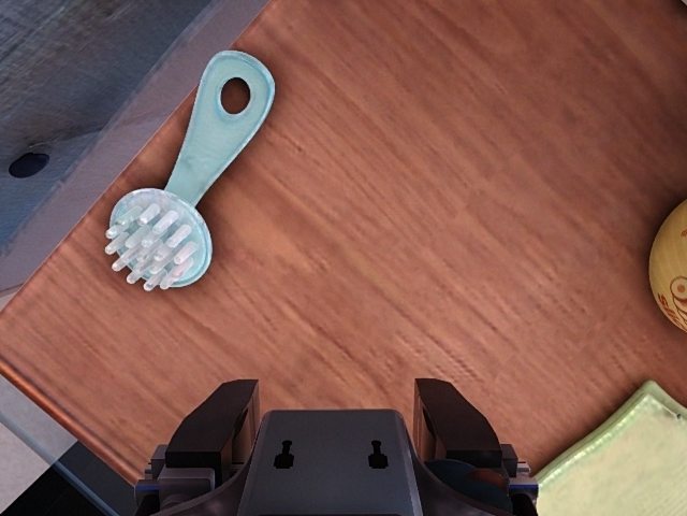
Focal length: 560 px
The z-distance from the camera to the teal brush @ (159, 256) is 0.20 metres.
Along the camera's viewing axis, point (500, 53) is 0.21 metres out.
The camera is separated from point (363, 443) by 0.10 metres.
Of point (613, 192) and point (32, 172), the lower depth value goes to point (613, 192).
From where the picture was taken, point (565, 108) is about 0.22 metres away.
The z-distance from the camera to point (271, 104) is 0.21 metres.
